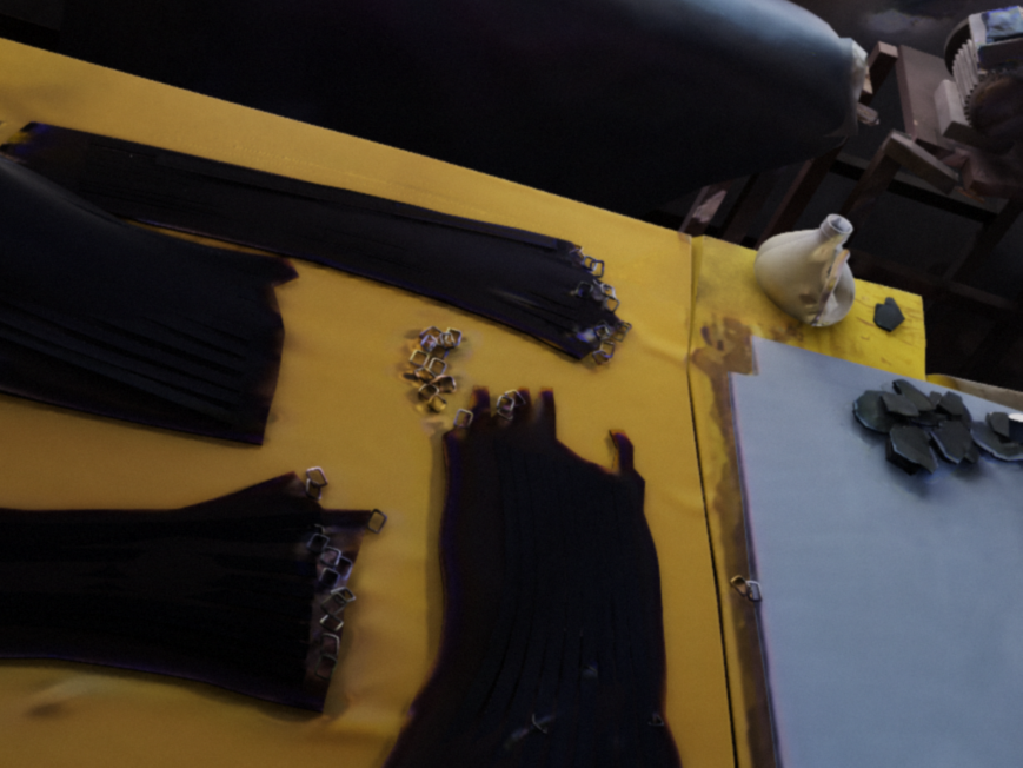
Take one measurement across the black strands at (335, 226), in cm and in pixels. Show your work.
Actual size ≈ 85.7 cm
Edge pixels: (21, 128), (614, 313)
Size in pixels = √((614 - 21)² + (313 - 128)²) = 621 px
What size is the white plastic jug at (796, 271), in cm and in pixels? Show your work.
Actual size ≈ 14.0 cm
Edge pixels: (754, 274), (849, 269)
Size in pixels = √((849 - 754)² + (274 - 269)²) = 95 px
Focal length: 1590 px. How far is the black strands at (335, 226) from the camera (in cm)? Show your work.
Distance from the camera = focal length × actual size / size in pixels = 1590 × 85.7 / 621 = 219.4 cm
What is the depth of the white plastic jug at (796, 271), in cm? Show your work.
Distance from the camera = focal length × actual size / size in pixels = 1590 × 14.0 / 95 = 234.3 cm
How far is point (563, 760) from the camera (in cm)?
171.7
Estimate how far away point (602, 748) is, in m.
1.747
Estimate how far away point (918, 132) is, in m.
2.910
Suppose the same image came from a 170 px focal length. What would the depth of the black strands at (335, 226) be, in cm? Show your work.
Distance from the camera = focal length × actual size / size in pixels = 170 × 85.7 / 621 = 23.5 cm
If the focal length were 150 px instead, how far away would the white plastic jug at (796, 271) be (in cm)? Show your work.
Distance from the camera = focal length × actual size / size in pixels = 150 × 14.0 / 95 = 22.1 cm
